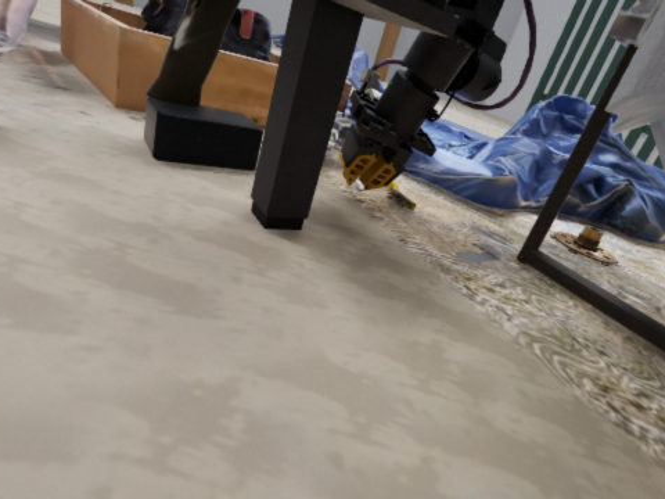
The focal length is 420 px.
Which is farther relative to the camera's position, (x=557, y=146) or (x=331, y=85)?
(x=557, y=146)

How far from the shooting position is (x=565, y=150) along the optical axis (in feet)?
2.937

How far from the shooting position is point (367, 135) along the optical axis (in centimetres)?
45.1

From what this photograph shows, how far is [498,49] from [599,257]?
0.343m

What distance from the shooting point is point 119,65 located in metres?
0.565

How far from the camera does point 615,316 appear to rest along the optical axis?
0.414 m

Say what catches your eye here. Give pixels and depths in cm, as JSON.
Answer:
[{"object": "brown metal gear disc", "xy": [586, 244], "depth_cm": 61.8}]

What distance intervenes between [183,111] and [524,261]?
427mm

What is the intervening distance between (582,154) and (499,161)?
275 mm

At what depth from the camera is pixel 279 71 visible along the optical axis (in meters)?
0.357

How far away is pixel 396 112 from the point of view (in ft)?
1.471

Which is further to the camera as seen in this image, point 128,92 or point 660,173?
point 660,173

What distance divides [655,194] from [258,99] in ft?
2.796

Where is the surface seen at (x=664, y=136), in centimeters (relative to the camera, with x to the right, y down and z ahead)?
(27.7, -9.4, 33.5)

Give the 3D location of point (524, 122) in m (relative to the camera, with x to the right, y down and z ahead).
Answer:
(0.415, -0.274, 0.884)

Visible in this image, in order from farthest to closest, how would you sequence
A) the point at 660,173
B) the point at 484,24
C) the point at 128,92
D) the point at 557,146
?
the point at 660,173 > the point at 557,146 > the point at 128,92 > the point at 484,24

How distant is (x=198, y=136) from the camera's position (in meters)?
0.465

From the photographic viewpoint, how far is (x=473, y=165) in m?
0.697
